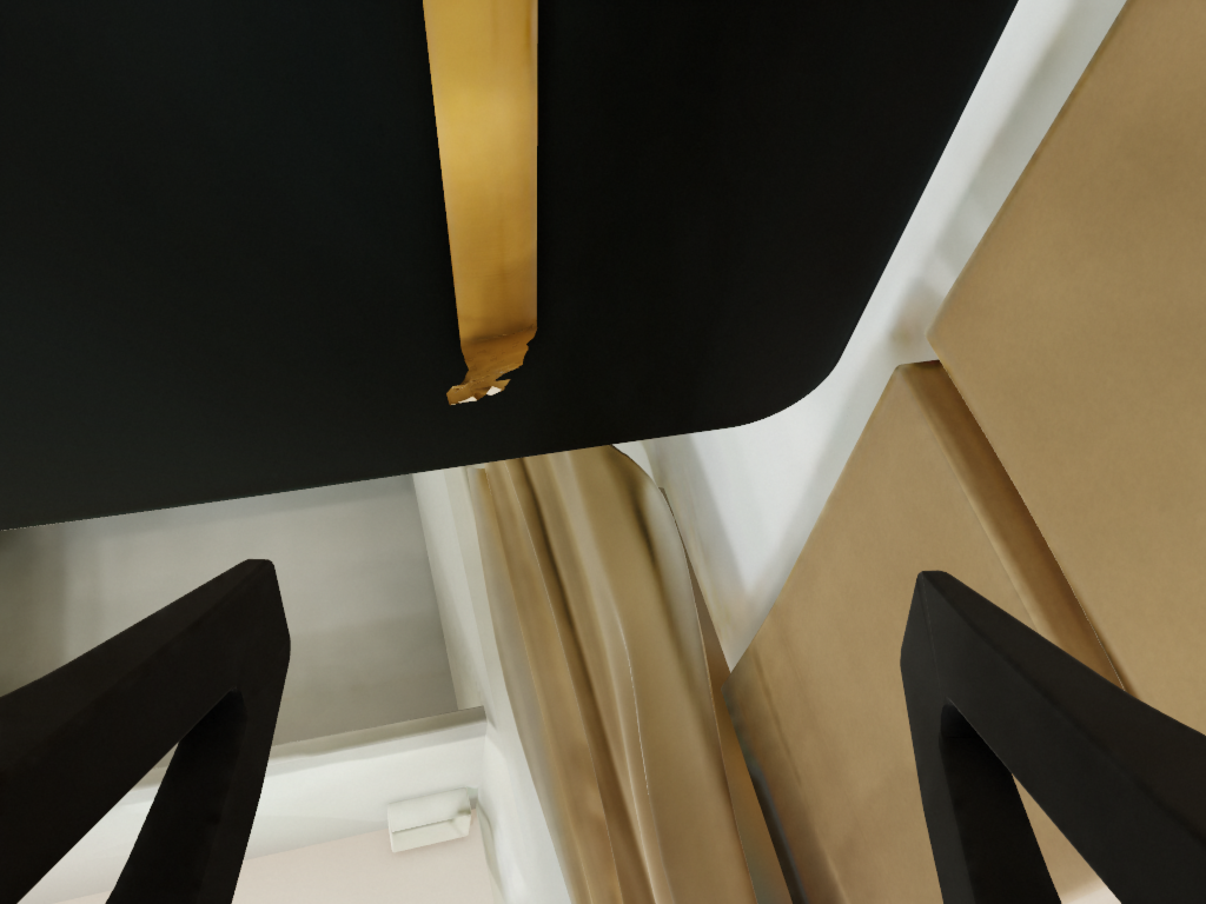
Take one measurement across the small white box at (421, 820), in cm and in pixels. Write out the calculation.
Actual size ~ 11.2 cm
Endpoints: (388, 828), (470, 810)
Apparent size = sqrt((470 - 388)**2 + (828 - 810)**2) = 84 px
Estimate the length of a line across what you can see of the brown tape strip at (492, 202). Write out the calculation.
Actual size ~ 4.5 cm
Endpoints: (445, 202), (536, 202)
Apparent size = 536 - 445 = 91 px
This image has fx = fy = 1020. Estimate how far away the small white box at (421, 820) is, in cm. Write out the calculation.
Depth = focal length * actual size / apparent size = 1020 * 11.2 / 84 = 136.0 cm
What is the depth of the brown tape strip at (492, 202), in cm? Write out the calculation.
Depth = focal length * actual size / apparent size = 1020 * 4.5 / 91 = 50.4 cm
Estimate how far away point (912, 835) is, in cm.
58.1
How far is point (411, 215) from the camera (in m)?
0.50
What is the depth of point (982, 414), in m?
0.48
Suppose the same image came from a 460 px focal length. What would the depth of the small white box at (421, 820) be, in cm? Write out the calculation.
Depth = focal length * actual size / apparent size = 460 * 11.2 / 84 = 61.3 cm
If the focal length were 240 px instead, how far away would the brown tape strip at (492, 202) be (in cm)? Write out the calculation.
Depth = focal length * actual size / apparent size = 240 * 4.5 / 91 = 11.9 cm
